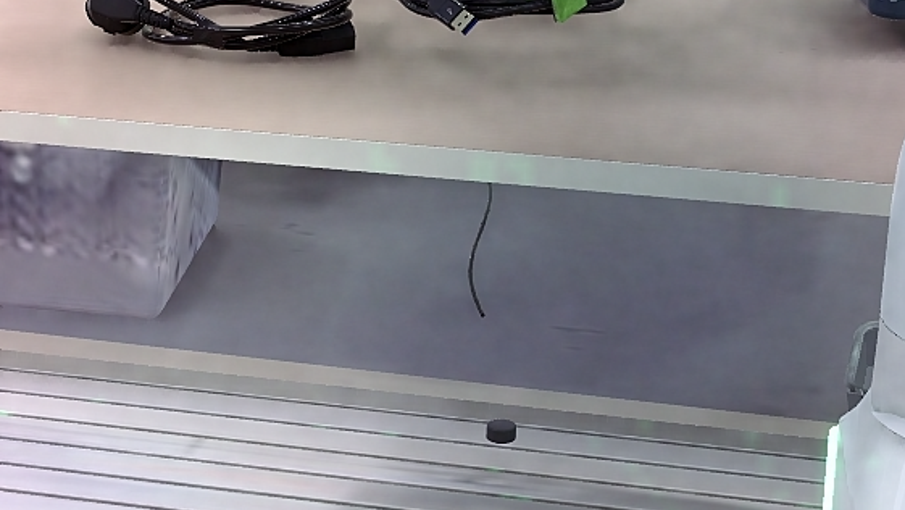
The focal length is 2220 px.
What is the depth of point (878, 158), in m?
1.214
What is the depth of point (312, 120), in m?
1.255
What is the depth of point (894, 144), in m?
1.243
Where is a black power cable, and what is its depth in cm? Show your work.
Location: (325, 34)
Endpoints: (85, 9), (352, 16)
Size in pixels = sqrt((352 - 85)**2 + (16 - 9)**2) = 267 px
Real size ~ 17.0 cm
Depth = focal length * real size / size in pixels = 2220 * 17.0 / 267 = 141.3 cm
